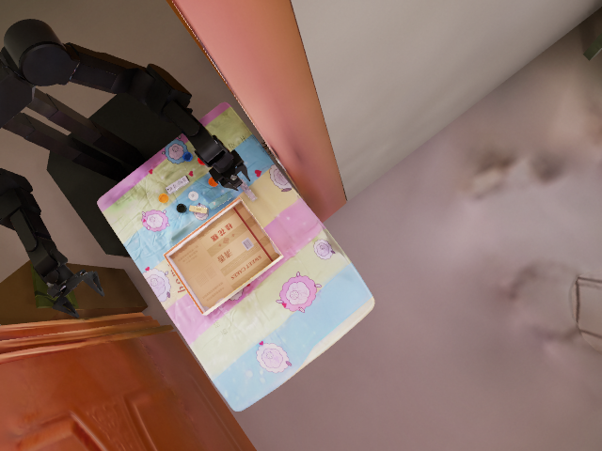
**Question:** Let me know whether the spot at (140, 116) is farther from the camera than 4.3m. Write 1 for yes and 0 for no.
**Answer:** 0

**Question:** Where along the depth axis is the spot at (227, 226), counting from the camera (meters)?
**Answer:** 1.55m

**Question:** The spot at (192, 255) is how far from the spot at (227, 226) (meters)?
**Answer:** 0.14m

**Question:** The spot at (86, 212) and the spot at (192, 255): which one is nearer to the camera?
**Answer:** the spot at (192, 255)

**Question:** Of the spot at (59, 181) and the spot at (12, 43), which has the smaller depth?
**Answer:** the spot at (12, 43)

